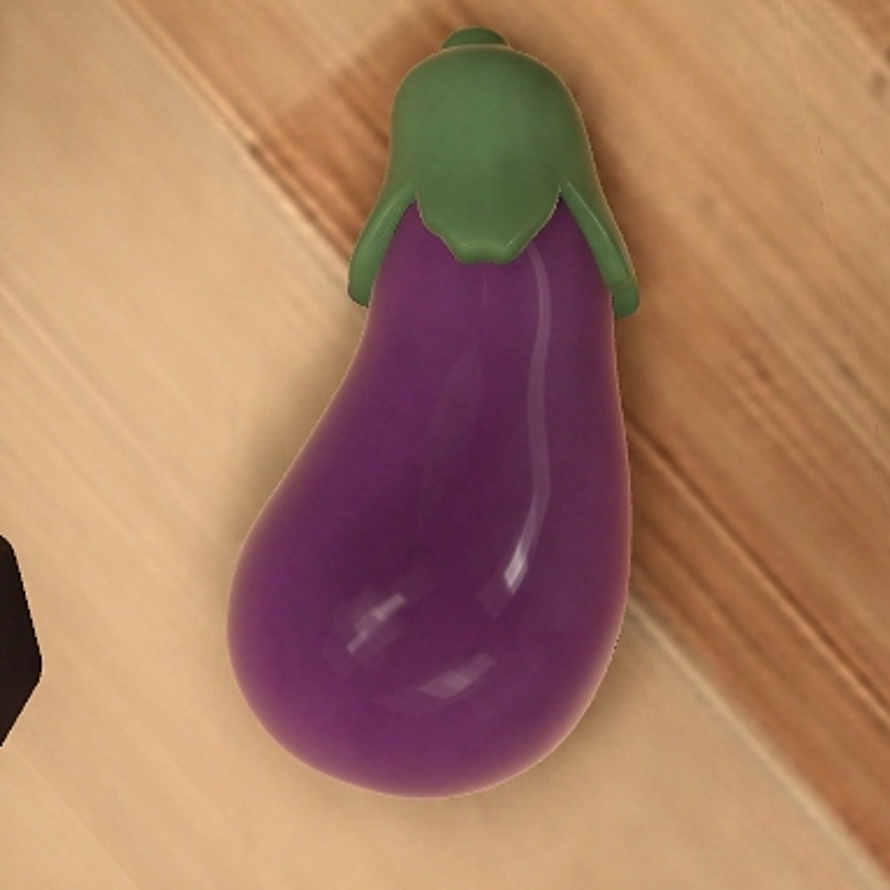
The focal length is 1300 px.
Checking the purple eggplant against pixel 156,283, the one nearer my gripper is the purple eggplant.
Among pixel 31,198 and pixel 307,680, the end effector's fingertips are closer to pixel 307,680.
